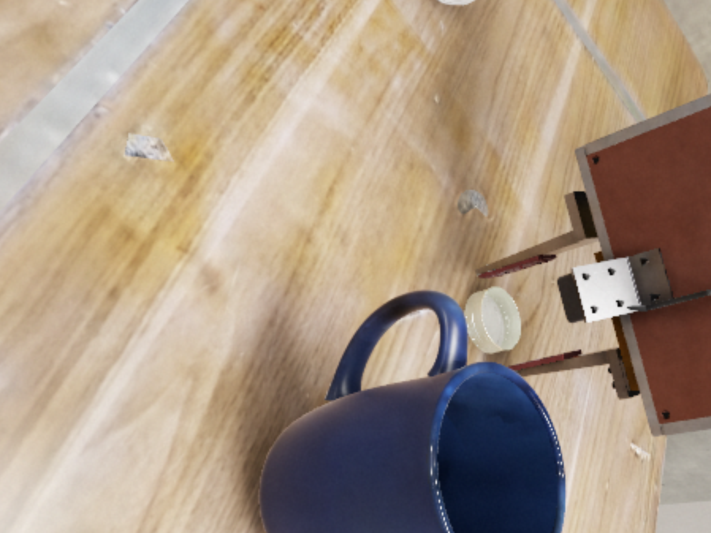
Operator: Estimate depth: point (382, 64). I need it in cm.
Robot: 48.5 cm.
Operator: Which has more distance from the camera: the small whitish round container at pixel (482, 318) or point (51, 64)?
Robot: The small whitish round container at pixel (482, 318).
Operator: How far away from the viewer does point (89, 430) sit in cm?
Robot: 30.6 cm.
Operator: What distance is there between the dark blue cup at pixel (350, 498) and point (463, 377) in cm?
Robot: 5.9 cm.
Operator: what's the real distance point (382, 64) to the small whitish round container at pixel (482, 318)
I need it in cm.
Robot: 16.3 cm.
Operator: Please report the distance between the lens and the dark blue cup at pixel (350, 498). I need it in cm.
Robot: 29.2 cm.
